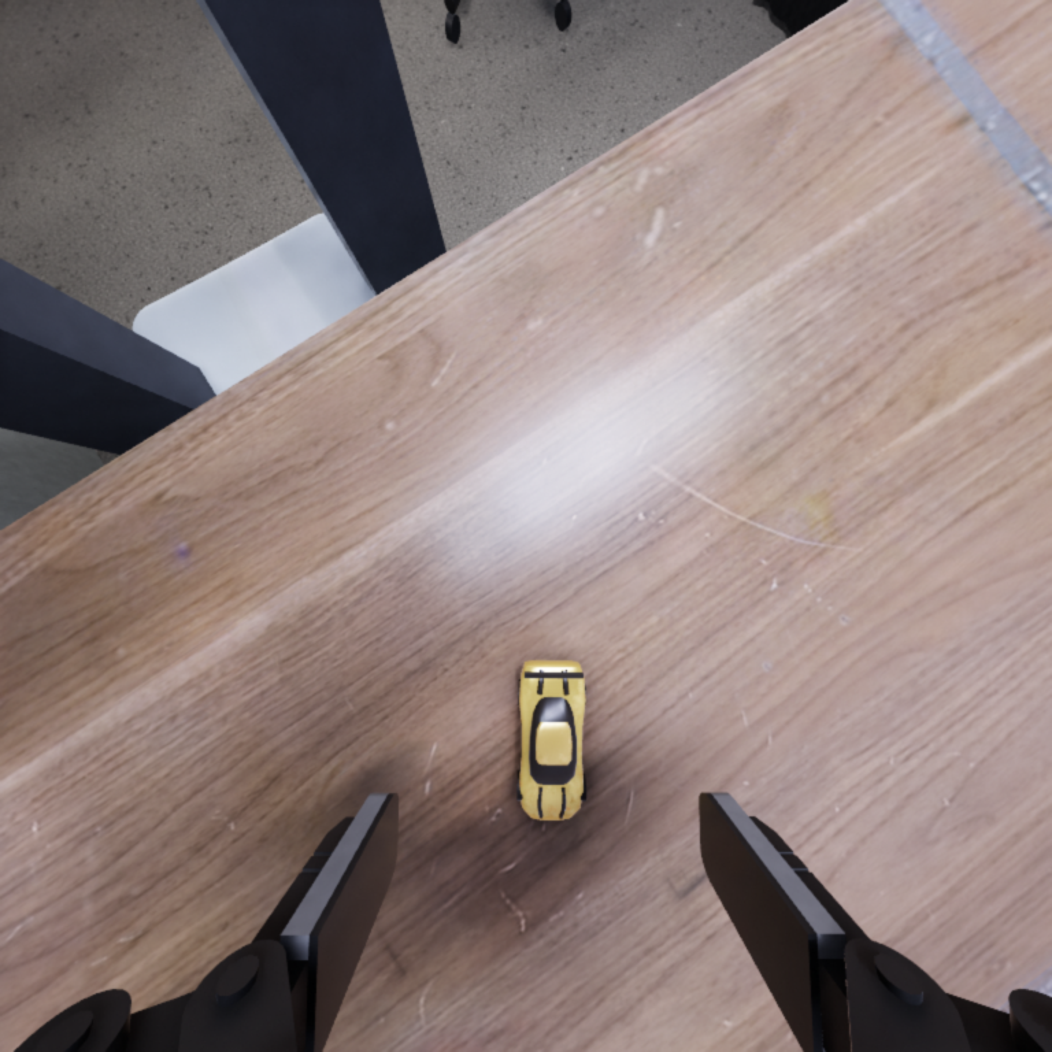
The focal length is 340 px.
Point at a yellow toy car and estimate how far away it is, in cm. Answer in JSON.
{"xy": [556, 684], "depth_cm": 15.0}
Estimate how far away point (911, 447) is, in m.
0.173
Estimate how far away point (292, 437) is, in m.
0.172
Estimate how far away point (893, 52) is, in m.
0.187
